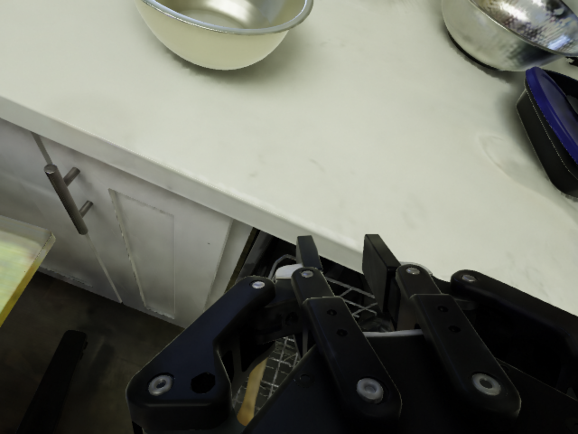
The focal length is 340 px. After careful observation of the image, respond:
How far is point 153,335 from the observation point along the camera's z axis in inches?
41.61

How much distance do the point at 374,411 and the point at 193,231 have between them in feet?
1.286

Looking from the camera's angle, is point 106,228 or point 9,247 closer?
point 9,247

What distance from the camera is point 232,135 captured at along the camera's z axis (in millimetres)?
337

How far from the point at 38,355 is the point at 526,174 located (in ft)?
4.016

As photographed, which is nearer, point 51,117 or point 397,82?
point 51,117

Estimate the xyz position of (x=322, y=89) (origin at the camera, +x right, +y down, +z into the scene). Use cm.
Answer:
(4.1, -15.6, 41.2)

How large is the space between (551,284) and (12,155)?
0.645 m

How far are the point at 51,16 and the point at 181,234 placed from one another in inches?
10.63

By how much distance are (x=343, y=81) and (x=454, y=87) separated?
0.193m

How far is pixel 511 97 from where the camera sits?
0.539 metres

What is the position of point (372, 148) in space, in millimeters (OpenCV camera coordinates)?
(96, -78, 387)

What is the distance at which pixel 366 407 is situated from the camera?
0.068 m

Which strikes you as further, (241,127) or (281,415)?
(241,127)

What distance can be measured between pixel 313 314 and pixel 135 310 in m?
1.131

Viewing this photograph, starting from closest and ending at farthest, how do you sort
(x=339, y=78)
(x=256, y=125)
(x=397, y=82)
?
(x=256, y=125)
(x=339, y=78)
(x=397, y=82)

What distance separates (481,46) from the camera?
505mm

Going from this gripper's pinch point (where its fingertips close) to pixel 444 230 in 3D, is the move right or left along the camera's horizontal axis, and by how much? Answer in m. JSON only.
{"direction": "right", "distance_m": 0.142}

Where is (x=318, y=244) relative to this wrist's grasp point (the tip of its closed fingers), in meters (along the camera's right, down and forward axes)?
(0.004, 0.008, 0.154)

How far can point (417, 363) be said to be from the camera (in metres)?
0.087

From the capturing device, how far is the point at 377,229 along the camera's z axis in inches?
13.14

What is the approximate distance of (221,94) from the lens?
1.176ft

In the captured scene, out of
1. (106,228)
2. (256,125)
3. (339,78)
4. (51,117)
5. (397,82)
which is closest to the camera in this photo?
(51,117)

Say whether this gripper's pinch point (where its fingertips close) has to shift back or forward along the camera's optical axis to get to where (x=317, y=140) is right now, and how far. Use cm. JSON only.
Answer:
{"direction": "forward", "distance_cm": 19.5}

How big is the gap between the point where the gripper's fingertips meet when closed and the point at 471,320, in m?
0.068

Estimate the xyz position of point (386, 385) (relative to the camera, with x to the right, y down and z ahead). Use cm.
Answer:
(2.1, 3.6, 7.2)

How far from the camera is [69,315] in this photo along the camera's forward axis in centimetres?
101.7
